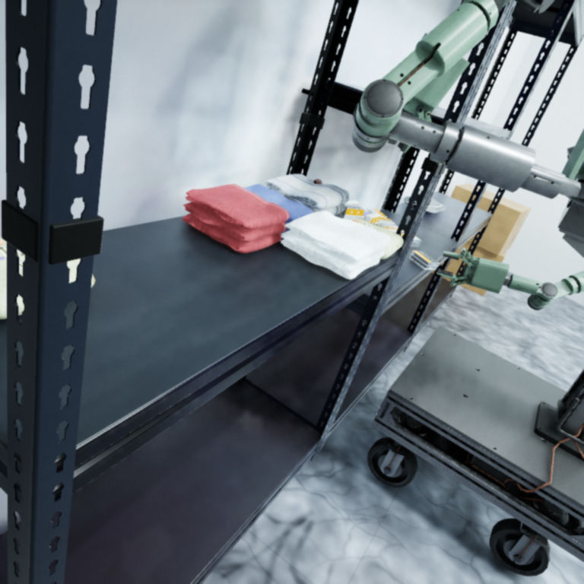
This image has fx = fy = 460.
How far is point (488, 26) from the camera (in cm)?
71.8
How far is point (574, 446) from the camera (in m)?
1.218
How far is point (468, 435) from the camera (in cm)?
115.7
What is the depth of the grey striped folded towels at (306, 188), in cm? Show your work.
True span ≈ 16.8 cm
Endpoints: (276, 177), (342, 203)
Span in the image = √((342 − 276)² + (203 − 177)²) = 71 px
Depth = focal length × true span / span in the image = 460 × 16.8 / 71 = 108.8 cm
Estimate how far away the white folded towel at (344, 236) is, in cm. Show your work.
True span ≈ 17.0 cm
Endpoints: (302, 217), (379, 252)
Span in the image = √((379 − 302)² + (252 − 217)²) = 85 px
Depth = focal length × true span / span in the image = 460 × 17.0 / 85 = 92.0 cm
